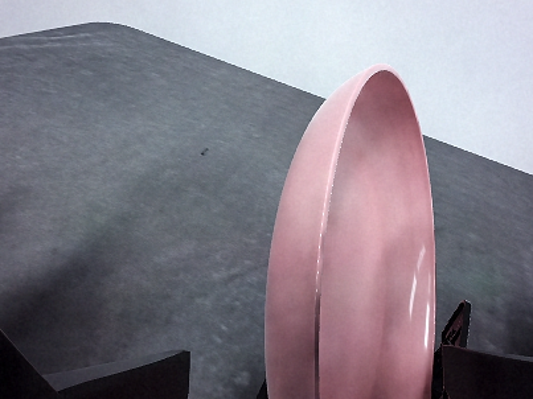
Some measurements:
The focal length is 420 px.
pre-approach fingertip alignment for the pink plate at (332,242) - right by 19 millimetres, then up by 26 millimetres
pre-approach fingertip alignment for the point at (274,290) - left by 9 millimetres, then up by 16 millimetres
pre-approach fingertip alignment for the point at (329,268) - right by 17 millimetres, then up by 15 millimetres
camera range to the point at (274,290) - 114 millimetres
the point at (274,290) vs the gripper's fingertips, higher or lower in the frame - higher
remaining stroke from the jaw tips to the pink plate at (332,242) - 82 millimetres
